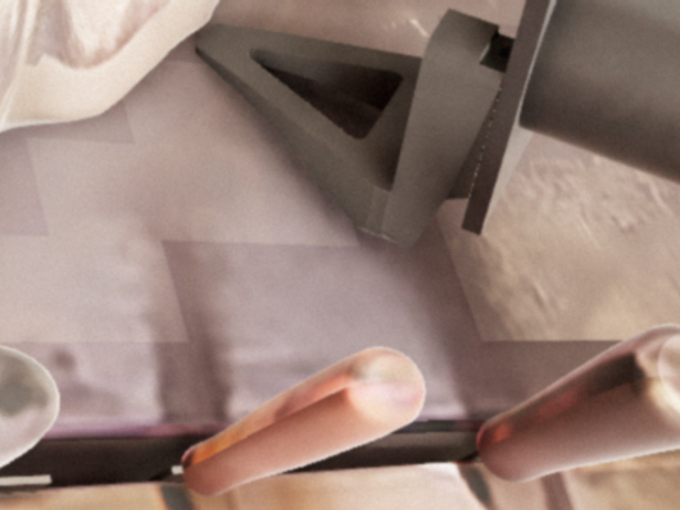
How far away from the viewer does the reddish-pink handled knife at [341, 405] sit? Answer: ~34.4 centimeters
How far away from the viewer does the brown handled knife at [662, 399] sit? Answer: ~35.0 centimeters
Planning a pinch grasp: is the reddish-pink handled knife at [341, 405] narrower than the 4 centimeters finger gap? Answer: Yep
